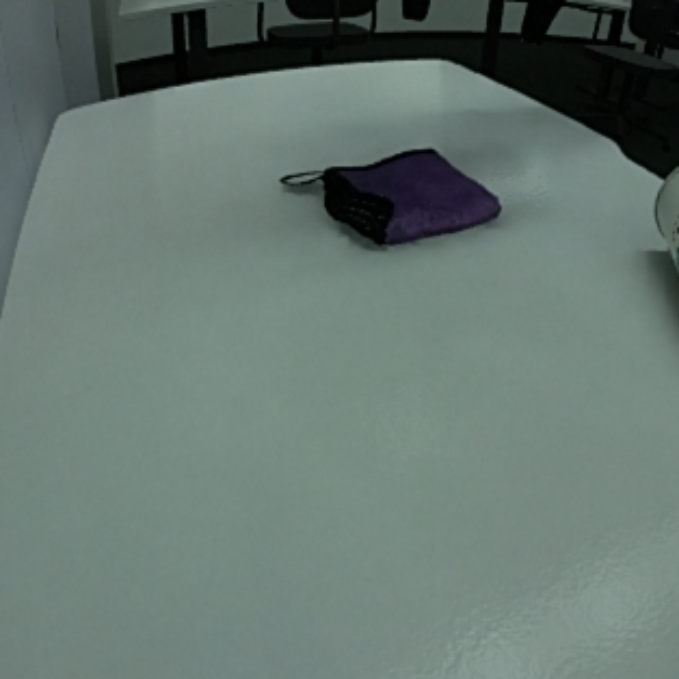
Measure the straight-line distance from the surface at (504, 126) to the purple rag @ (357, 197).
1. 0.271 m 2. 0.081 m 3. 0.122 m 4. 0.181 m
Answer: 1
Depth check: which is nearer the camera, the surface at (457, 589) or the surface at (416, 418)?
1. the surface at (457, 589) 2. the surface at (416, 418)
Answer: 1
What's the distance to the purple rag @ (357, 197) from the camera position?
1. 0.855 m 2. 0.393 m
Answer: 2
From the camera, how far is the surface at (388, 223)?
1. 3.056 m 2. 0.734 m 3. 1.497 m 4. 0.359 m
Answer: 4
